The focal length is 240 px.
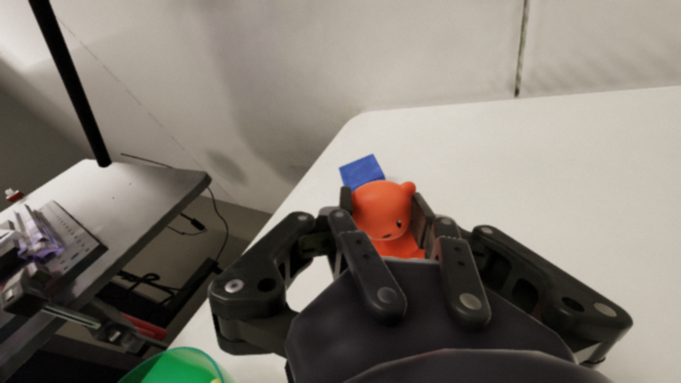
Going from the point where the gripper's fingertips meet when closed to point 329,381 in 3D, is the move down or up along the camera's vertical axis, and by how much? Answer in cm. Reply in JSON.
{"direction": "down", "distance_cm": 3.8}

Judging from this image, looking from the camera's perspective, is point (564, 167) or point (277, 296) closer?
point (277, 296)

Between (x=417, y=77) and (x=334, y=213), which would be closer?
(x=334, y=213)

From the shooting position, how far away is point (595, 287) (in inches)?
7.71

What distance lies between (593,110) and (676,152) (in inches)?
4.05

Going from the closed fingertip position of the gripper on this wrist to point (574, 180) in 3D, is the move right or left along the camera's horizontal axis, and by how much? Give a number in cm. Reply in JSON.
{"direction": "right", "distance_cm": 23.0}

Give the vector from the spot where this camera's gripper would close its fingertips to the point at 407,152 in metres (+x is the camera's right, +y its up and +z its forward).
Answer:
(0.085, 0.071, 0.230)

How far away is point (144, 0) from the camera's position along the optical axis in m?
0.647

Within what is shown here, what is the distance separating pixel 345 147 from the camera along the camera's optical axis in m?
0.484

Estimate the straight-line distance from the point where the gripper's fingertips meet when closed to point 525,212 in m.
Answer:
0.194

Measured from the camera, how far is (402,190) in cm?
15.6

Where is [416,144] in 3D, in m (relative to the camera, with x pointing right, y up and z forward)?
(0.128, 0.079, 0.409)

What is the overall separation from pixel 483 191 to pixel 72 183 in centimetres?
98.7

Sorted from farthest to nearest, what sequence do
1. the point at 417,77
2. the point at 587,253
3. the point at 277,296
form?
the point at 417,77 > the point at 587,253 > the point at 277,296

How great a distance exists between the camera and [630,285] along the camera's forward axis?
18.9cm

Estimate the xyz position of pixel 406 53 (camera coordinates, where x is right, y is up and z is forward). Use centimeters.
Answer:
(11.8, 24.6, 43.1)

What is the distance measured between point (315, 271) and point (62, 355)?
34.1 cm

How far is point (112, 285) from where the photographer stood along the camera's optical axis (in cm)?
86.0

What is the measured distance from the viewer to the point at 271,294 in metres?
0.075

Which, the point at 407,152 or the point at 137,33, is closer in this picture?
the point at 407,152

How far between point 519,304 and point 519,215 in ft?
0.642

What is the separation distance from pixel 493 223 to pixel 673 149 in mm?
196

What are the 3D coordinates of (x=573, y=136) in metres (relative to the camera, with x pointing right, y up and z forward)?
(0.295, 0.069, 0.306)

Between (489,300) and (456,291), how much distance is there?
16 mm

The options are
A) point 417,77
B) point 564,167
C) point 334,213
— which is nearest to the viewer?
point 334,213

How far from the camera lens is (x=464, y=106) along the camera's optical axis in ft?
1.432

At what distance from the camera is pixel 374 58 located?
1.523 ft
